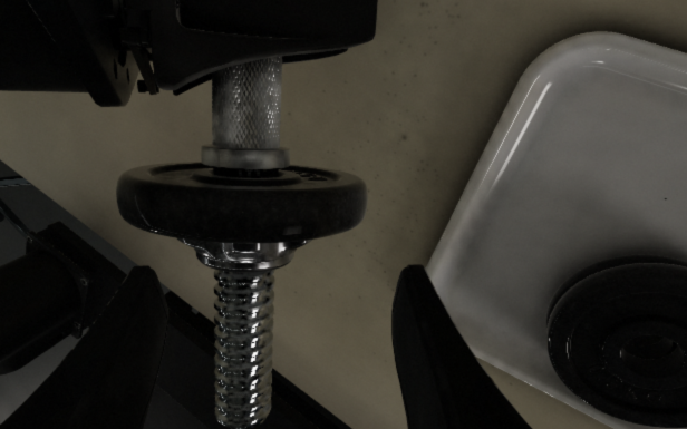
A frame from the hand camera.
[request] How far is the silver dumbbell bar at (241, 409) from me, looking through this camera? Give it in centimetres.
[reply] It's roughly 17.7 cm from the lens.
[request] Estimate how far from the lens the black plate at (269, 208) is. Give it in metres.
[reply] Its depth is about 0.129 m.
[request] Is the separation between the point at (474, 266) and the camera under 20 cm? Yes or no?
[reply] No
